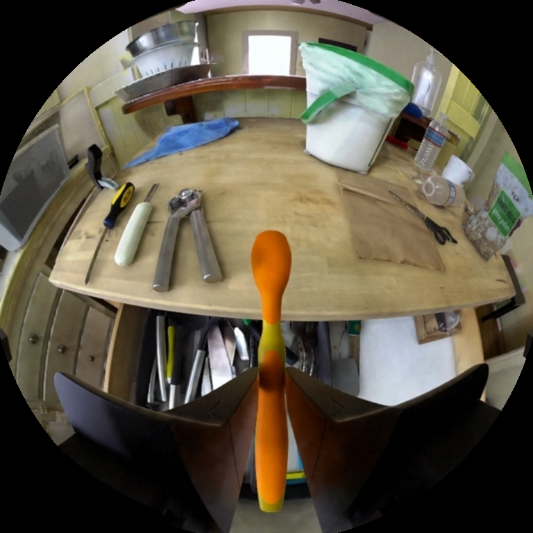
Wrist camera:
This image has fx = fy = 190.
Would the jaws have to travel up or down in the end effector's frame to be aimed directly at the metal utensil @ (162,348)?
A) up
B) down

B) down

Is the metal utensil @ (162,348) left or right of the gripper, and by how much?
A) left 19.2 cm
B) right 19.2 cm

A) left 19.2 cm

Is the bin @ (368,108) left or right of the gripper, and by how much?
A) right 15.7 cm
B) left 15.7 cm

A) right 15.7 cm

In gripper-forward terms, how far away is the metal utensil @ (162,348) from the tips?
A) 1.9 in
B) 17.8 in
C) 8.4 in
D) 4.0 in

C) 8.4 in

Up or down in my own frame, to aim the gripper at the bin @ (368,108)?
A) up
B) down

A) up

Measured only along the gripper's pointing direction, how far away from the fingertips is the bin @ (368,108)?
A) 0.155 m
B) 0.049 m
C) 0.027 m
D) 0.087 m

D) 0.087 m

